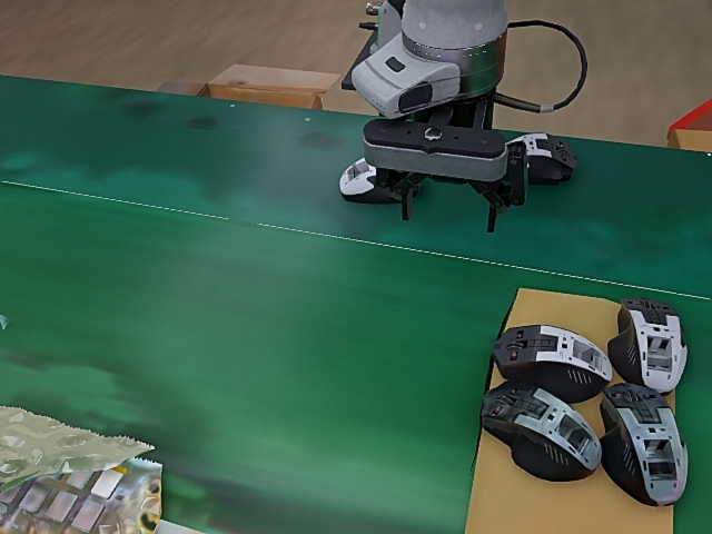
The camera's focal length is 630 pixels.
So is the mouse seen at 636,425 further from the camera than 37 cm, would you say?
yep
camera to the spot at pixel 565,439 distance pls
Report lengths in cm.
58.0
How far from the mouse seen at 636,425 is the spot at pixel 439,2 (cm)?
39.5
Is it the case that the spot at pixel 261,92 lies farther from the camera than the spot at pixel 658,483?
yep
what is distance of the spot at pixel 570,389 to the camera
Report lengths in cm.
62.5
